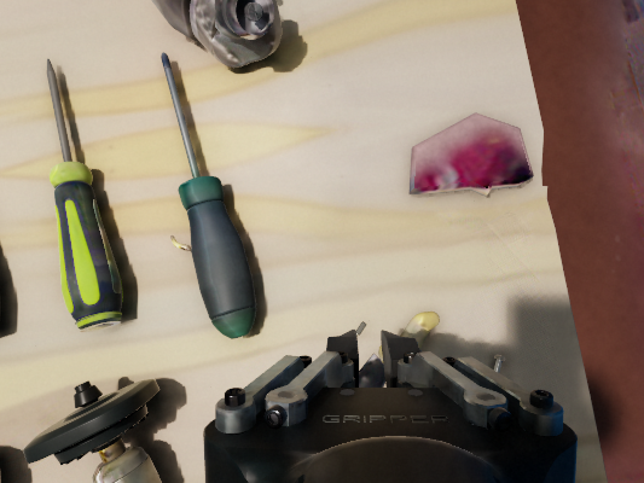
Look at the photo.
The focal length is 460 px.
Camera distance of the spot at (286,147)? 13.8 inches.
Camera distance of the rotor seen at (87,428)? 10.2 inches.
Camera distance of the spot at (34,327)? 13.3 inches.
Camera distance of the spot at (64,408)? 12.9 inches.
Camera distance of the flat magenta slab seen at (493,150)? 12.9 inches.
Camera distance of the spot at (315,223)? 13.4 inches.
